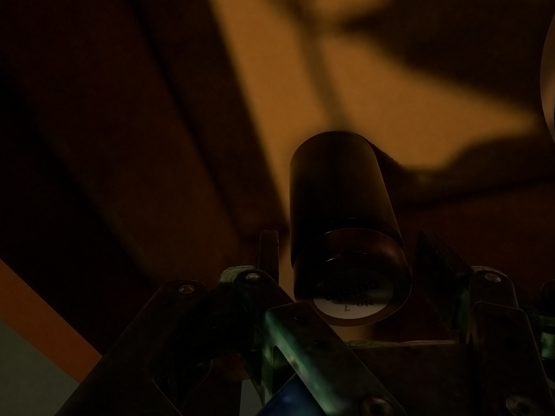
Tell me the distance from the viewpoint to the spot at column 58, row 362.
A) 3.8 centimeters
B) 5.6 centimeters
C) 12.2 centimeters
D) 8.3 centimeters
C
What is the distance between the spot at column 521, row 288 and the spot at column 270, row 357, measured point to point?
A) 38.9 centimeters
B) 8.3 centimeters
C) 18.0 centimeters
B
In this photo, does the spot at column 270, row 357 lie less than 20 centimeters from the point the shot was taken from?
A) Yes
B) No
A
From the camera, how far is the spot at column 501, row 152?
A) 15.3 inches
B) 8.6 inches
B
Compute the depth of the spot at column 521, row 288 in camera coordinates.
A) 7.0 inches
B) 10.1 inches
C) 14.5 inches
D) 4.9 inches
D
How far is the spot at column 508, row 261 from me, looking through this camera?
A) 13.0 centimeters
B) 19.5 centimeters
B
